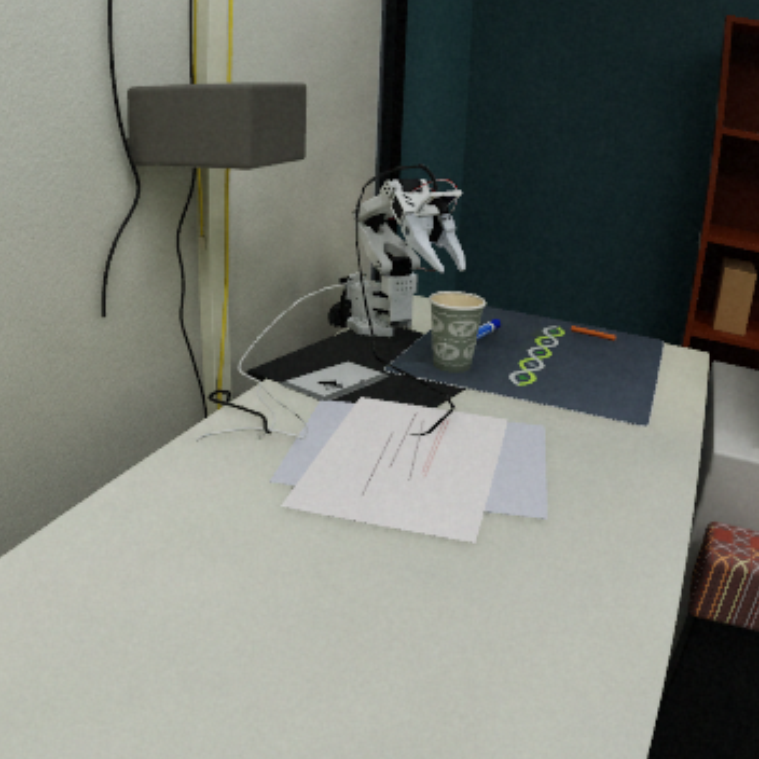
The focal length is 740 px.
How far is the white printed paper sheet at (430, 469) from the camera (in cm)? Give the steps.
Actual size ~ 19.4 cm
Edge pixels: (321, 449), (491, 481)
Apparent size = sqrt((491 - 321)**2 + (481 - 449)**2) = 173 px
Distance from the camera = focal length * actual size / apparent size = 740 * 19.4 / 173 = 83.0 cm
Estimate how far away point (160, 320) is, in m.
0.912
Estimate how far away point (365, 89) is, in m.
1.284
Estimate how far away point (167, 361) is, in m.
0.943
